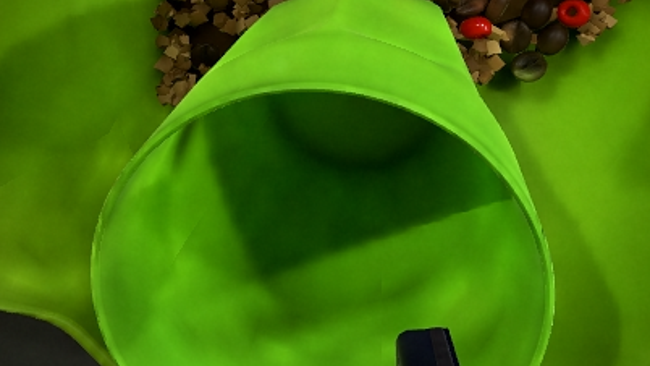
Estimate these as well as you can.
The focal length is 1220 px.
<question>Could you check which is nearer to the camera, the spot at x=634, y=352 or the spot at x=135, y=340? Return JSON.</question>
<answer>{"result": "spot at x=135, y=340"}</answer>
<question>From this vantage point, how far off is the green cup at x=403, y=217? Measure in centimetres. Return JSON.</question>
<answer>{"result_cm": 31}</answer>
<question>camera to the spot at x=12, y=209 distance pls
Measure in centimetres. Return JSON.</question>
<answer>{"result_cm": 28}</answer>
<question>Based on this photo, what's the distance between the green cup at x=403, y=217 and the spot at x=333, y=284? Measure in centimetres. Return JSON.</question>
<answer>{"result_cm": 3}</answer>
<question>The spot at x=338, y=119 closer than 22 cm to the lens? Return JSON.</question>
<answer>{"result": false}</answer>
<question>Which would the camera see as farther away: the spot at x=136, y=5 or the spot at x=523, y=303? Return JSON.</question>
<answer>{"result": "spot at x=136, y=5"}</answer>
